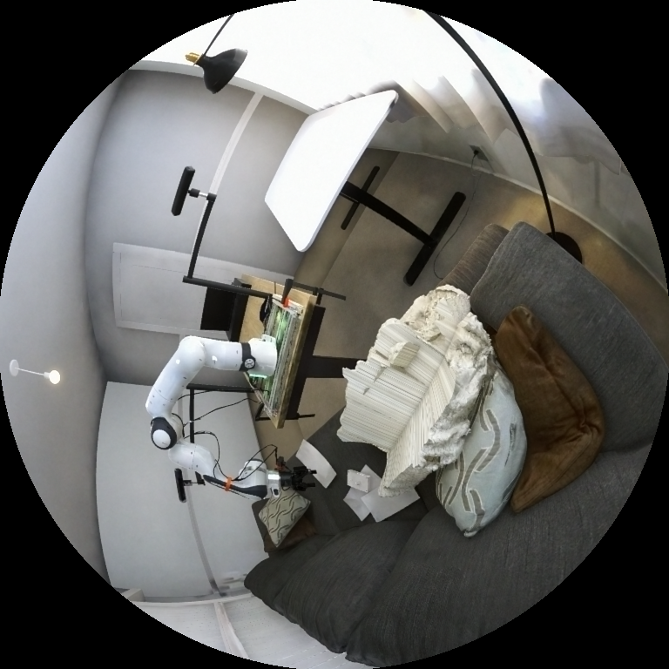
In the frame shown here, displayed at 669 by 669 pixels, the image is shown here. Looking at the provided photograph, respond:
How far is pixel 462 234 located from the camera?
104.8cm

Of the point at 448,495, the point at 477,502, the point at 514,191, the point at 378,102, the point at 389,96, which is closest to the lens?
the point at 477,502

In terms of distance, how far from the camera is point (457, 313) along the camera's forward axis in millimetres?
554

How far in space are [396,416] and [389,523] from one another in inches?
18.23

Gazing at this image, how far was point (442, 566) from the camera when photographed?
243 mm

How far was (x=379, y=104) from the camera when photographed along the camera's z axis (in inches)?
22.12

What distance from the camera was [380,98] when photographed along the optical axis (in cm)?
55.9

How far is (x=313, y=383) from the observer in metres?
2.085

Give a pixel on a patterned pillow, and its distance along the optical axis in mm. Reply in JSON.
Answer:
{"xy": [489, 469], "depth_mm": 310}

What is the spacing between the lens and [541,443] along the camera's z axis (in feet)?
0.868

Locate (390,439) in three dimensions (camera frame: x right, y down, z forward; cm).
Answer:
(18.2, 34.0, 68.4)

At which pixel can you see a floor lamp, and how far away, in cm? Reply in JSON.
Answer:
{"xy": [564, 239], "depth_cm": 58.1}

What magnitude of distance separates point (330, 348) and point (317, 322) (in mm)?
1013

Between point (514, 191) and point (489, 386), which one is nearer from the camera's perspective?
point (489, 386)

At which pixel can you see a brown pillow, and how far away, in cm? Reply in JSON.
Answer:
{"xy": [528, 348], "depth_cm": 29.3}

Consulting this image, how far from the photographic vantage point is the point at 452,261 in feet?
3.618

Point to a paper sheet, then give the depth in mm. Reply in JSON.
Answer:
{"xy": [322, 466], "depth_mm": 1058}

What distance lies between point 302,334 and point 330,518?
1039 millimetres

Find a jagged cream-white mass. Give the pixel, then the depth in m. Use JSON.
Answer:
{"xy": [403, 388], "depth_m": 0.630}

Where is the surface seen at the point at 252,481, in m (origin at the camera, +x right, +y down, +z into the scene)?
(-0.317, 0.564, 0.729)

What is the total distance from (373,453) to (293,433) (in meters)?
1.682

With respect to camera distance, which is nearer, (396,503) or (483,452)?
(483,452)
